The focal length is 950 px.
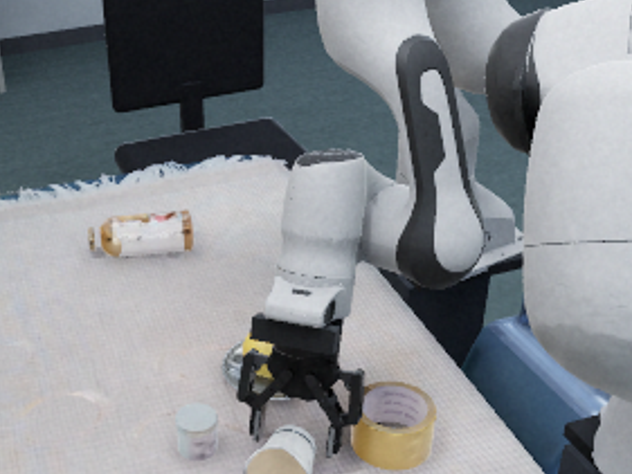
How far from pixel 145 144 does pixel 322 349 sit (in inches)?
65.47

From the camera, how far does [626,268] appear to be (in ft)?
1.836

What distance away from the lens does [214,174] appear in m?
1.752

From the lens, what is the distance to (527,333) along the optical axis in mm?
1422

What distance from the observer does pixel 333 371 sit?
1.064 metres

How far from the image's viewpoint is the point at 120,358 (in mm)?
1271

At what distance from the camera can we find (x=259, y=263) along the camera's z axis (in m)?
1.489

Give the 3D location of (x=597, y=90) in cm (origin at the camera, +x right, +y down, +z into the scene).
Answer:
(15.8, -8.3, 58.1)

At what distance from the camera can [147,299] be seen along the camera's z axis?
139.4cm

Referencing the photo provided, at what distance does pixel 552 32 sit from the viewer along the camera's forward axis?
680 mm

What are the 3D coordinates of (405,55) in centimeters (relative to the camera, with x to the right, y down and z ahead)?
(8.5, -17.9, 97.4)

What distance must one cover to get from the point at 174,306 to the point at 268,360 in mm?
340
